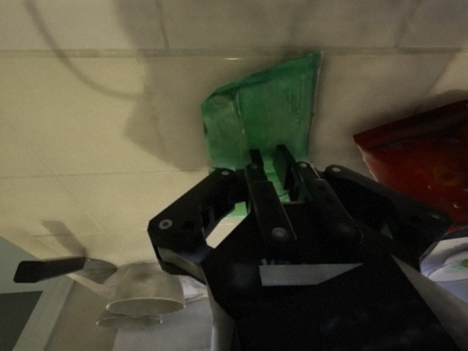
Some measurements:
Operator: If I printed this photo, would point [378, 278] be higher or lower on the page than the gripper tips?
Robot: In the photo, point [378, 278] appears lower than the gripper tips.
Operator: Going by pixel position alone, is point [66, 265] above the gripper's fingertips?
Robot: No.
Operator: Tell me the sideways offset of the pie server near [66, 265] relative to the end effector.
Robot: Should be 9.3 inches left.
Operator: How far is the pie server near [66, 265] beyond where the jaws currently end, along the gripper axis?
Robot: I'd say 0.4 inches.
